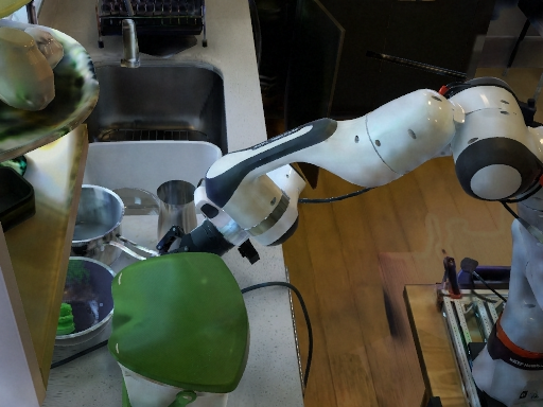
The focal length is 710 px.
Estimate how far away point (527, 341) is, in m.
1.31
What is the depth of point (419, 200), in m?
3.11
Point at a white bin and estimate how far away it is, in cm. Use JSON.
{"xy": [170, 355], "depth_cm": 103.1}
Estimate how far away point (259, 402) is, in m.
1.24
